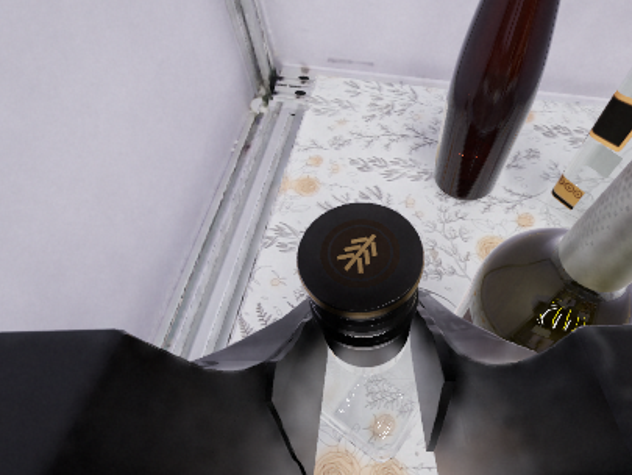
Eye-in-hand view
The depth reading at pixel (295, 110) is 0.546 m.
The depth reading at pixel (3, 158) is 0.284 m.
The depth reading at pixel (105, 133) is 0.360 m.
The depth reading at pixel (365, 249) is 0.085 m.
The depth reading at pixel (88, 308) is 0.357 m.
